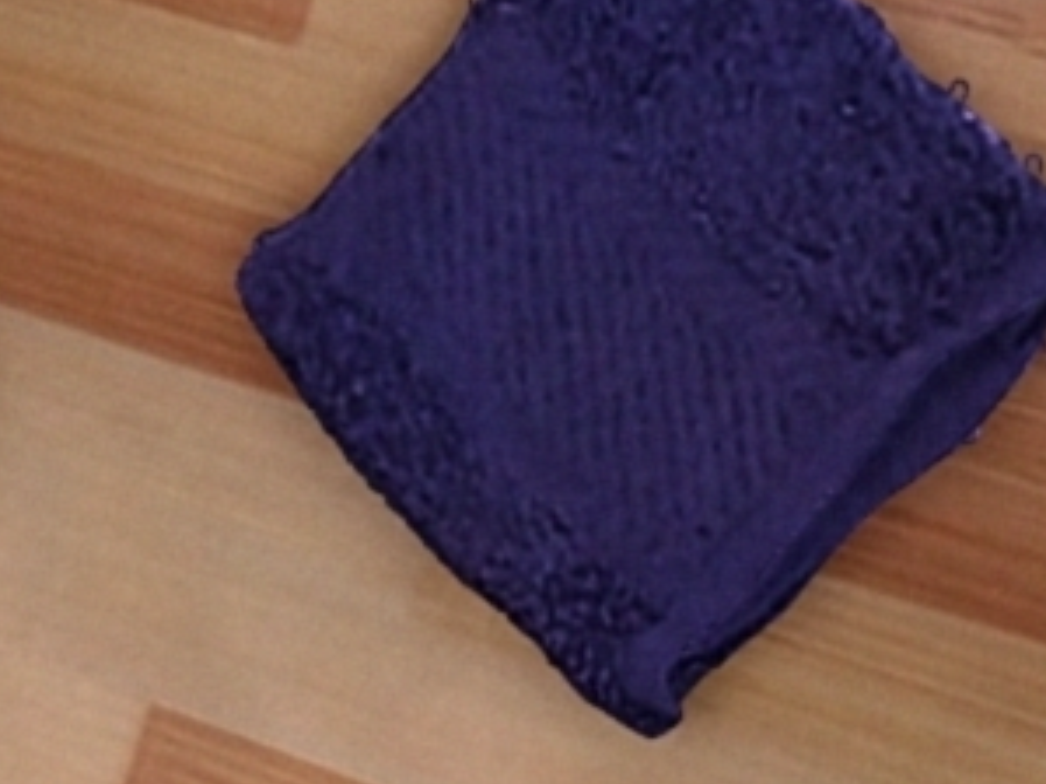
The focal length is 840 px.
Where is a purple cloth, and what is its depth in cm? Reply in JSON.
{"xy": [708, 127], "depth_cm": 13.2}
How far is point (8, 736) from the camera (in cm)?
15.4
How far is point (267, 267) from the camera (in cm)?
14.0
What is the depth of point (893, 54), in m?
0.13
